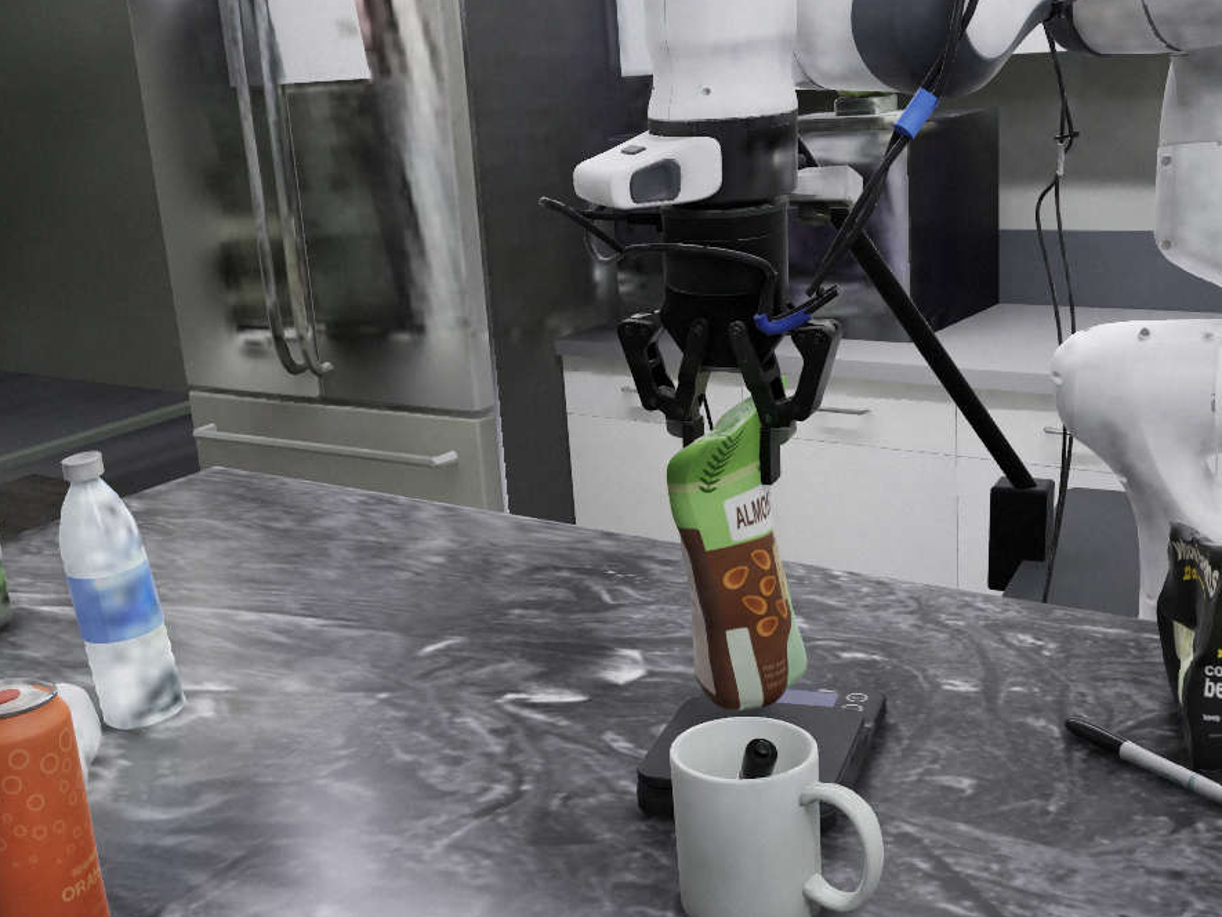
> Need the closer of the water bottle at column 137, row 644 and the orange can to the camera.
orange can
> Please tell me the depth of the white mug at column 731, row 823 as seen from the camera. (in inches) Just the number.
33.6
> open gripper how much for the water bottle at column 137, row 644? (in inches) Just the number.
2.4
> The water bottle at column 137, row 644: how long? (in inches) Just the number.
7.6
